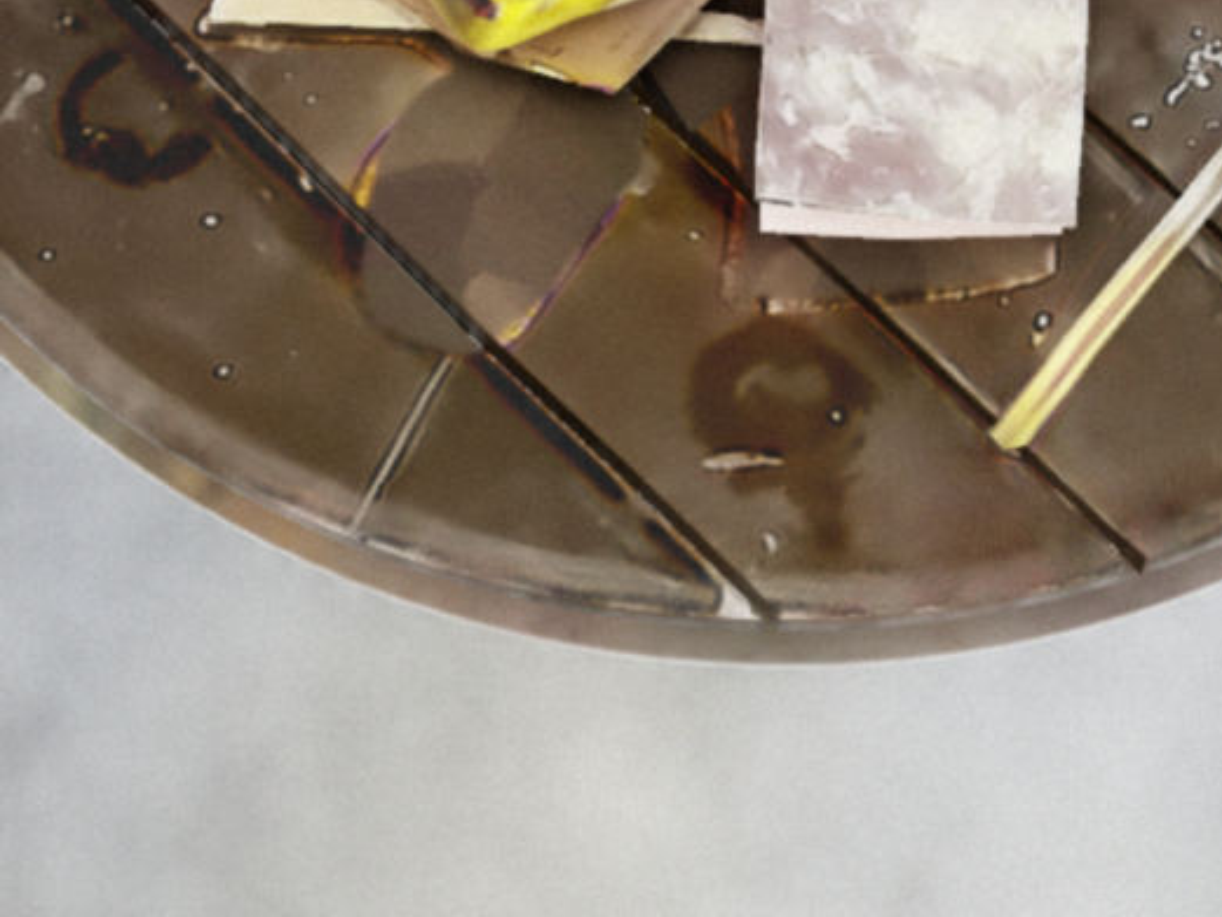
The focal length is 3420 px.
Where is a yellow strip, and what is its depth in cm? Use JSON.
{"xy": [1119, 296], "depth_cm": 116.5}
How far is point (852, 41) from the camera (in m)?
1.167
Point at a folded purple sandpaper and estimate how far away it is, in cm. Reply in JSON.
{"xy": [920, 104], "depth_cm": 116.0}
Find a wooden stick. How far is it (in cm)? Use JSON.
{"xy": [381, 12], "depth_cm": 117.8}
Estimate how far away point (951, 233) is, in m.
1.168
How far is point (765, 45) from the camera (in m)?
1.160
